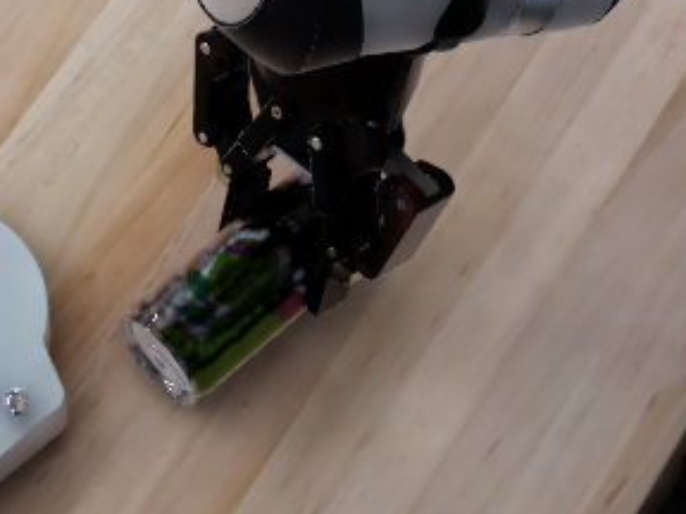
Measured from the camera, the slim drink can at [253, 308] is 1.44 m away.
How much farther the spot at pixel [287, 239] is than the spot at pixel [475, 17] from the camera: 0.24 m.
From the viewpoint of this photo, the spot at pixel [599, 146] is 1.54 m away.
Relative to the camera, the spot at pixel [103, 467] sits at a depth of 1.46 m.
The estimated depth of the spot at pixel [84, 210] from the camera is 1.53 m.
